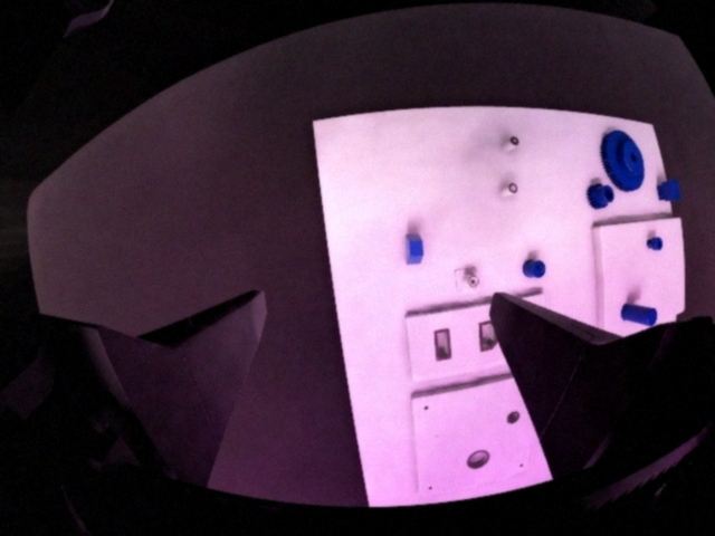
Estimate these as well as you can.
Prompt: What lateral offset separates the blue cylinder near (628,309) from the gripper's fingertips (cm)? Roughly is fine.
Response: right 23

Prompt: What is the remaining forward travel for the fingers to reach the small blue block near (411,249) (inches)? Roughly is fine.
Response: 4

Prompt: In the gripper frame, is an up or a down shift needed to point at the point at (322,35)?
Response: up

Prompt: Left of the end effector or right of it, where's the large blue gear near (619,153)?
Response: right

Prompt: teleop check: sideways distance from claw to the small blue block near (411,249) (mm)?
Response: right 26

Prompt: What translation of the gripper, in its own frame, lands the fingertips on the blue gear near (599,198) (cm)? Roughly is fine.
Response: right 20 / up 4 / forward 11

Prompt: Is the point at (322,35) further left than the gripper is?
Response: Yep.

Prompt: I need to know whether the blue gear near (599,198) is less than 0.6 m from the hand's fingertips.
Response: Yep.

